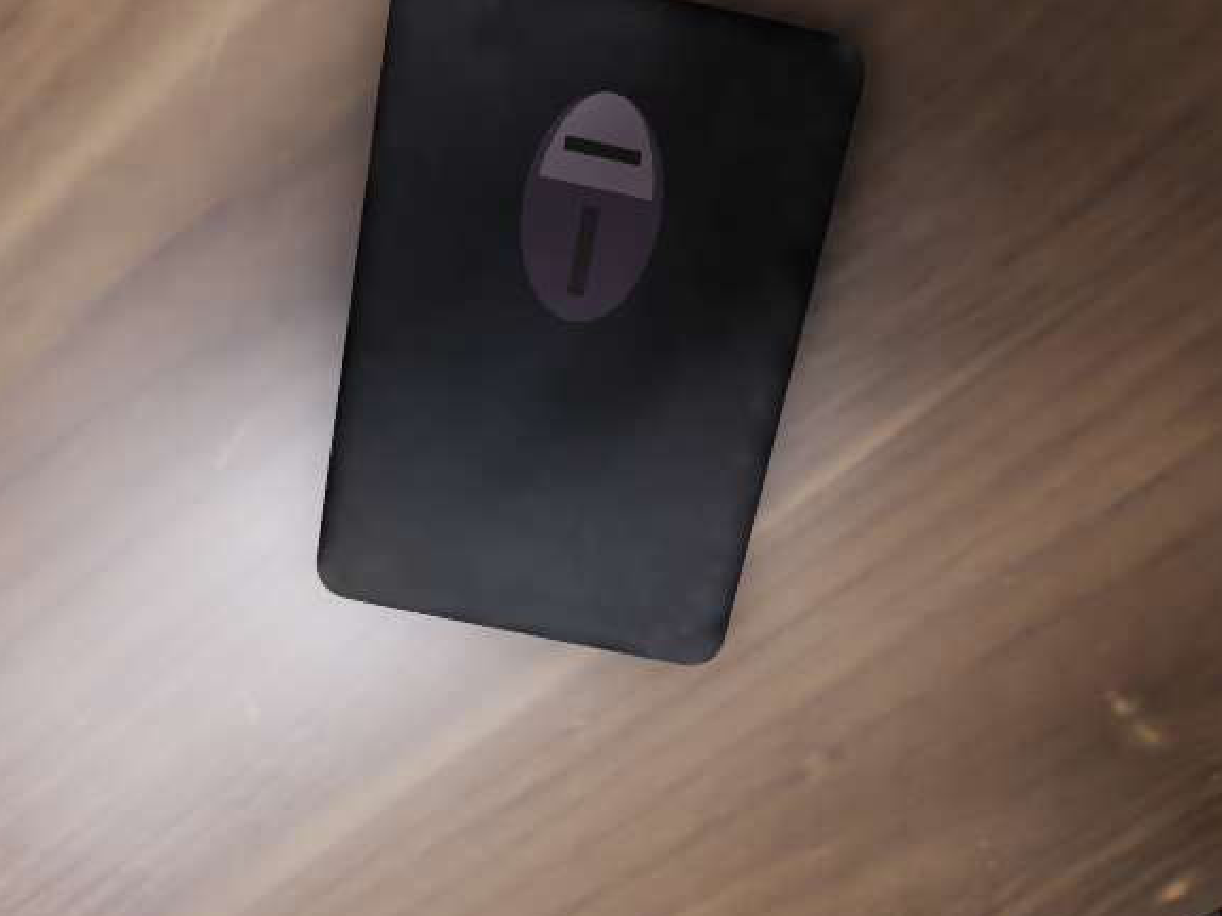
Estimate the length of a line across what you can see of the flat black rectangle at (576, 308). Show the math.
Physical size ~ 6.6 cm
Edge pixels: (355, 264), (796, 352)
Size in pixels = sqrt((796 - 355)**2 + (352 - 264)**2) = 450 px
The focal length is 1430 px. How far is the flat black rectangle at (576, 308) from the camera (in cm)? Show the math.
Depth = focal length * physical size / size in pixels = 1430 * 6.6 / 450 = 21.0 cm
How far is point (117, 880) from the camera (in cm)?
25.5
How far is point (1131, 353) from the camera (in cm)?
21.9
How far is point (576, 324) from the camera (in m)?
0.21
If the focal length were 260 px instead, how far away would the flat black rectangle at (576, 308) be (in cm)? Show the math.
Depth = focal length * physical size / size in pixels = 260 * 6.6 / 450 = 3.8 cm
